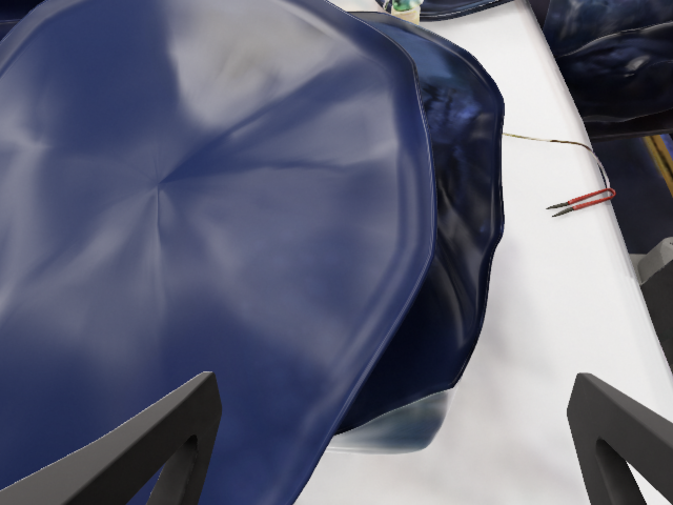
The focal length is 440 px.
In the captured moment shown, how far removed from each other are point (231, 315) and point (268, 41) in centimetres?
23.1

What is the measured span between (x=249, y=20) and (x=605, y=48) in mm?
710

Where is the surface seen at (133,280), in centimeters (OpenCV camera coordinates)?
(-12.6, 1.7, 28.1)

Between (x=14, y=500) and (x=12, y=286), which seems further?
(x=12, y=286)

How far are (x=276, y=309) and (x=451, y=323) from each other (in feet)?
0.375

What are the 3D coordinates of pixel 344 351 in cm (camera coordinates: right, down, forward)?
(0.5, 5.3, 23.5)

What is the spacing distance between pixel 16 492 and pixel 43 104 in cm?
36.5

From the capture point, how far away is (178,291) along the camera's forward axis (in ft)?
0.896

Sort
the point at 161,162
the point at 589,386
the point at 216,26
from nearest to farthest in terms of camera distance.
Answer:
the point at 589,386, the point at 161,162, the point at 216,26

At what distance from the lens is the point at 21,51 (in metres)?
0.385

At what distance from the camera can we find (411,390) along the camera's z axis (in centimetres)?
29.2

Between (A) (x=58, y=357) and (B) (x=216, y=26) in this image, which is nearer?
(A) (x=58, y=357)

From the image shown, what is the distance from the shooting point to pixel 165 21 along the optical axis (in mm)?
372

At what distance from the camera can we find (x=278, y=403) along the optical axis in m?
0.242

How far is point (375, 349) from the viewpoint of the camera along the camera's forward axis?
0.228m

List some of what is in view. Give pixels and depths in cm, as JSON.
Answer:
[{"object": "dark navy bag", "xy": [618, 81], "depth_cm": 79.5}, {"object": "red handled thread snips", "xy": [580, 207], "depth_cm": 60.2}]

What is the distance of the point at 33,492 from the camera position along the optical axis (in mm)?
66

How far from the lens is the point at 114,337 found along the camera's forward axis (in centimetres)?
27.3
